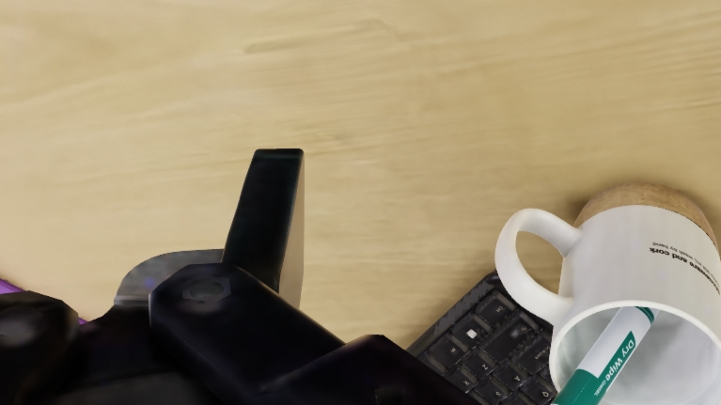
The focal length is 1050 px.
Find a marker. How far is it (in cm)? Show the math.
Location: (598, 372)
Opposite edges: (590, 349), (620, 371)
Size in pixels = sqrt((620 - 590)^2 + (371 - 349)^2) = 37 px
Physical size: about 1.8 cm
Depth = focal length * physical size / size in pixels = 1050 * 1.8 / 37 = 51.1 cm
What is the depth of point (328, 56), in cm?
60.6
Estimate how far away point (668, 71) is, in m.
0.567
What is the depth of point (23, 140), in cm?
68.0
